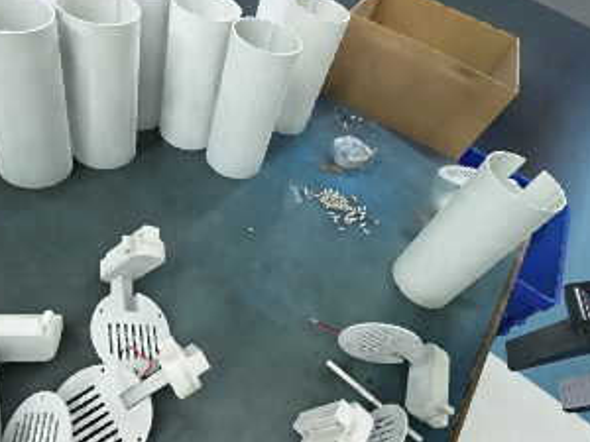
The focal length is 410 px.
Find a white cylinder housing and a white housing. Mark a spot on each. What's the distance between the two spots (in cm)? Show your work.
White cylinder housing: pixel (36, 130), depth ≈ 43.4 cm
White housing: pixel (488, 234), depth ≈ 42.0 cm
Offset in the image plane ≈ 48.7 cm
Depth offset = 43.4 - 42.0 = 1.4 cm
Distance = sqrt(offset in the image plane^2 + depth offset^2) = sqrt(48.7^2 + 1.4^2) = 48.7 cm
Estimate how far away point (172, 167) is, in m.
0.57
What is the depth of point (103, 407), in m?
0.34
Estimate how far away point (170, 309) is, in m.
0.44
